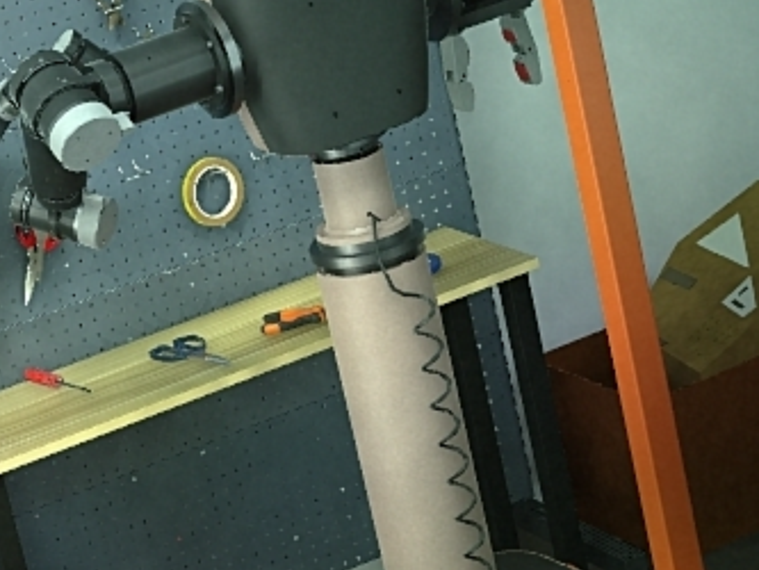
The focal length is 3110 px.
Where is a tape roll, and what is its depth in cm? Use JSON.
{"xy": [233, 208], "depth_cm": 495.6}
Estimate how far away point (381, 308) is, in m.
4.315
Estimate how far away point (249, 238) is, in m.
5.005
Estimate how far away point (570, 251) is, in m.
5.473
